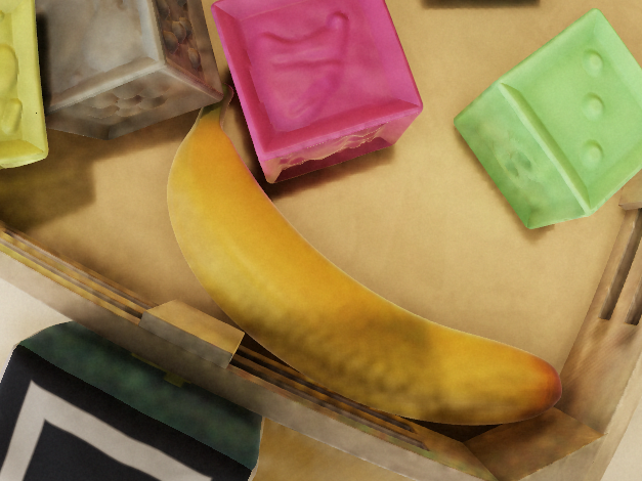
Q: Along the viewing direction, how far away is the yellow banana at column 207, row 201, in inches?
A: 7.2 in
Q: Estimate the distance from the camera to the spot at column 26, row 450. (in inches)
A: 5.4 in
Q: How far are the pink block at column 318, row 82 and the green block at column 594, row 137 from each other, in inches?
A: 3.7 in
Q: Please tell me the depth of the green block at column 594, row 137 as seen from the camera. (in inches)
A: 6.9 in
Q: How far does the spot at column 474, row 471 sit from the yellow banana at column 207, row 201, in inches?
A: 5.0 in
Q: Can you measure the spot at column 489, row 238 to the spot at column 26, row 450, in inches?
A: 7.2 in
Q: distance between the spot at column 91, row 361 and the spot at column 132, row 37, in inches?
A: 3.8 in
